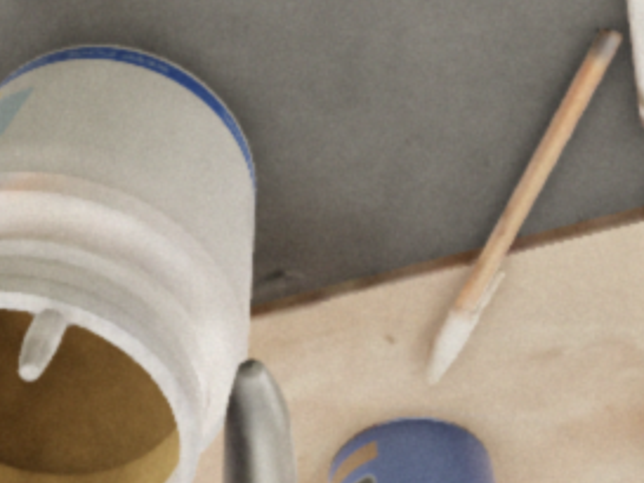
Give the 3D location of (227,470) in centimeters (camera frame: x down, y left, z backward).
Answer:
(2.4, 1.0, -8.9)

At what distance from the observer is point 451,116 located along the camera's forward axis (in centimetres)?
32.8

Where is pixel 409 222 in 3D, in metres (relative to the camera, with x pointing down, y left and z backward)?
(-0.007, -0.034, -0.348)

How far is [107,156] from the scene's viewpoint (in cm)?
22.5

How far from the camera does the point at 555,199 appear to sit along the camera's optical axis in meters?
0.35

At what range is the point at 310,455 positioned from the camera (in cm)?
39.3

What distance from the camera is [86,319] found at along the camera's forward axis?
0.611 feet

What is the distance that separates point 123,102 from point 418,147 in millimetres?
121

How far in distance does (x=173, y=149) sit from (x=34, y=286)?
7.4 cm

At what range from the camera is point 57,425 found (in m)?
0.28

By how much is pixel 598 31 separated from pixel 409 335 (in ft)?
0.44

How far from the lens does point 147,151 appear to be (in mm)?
237

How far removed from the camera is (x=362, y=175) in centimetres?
33.7

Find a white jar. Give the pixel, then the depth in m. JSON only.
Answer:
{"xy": [83, 151], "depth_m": 0.223}

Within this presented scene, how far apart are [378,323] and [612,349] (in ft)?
0.33
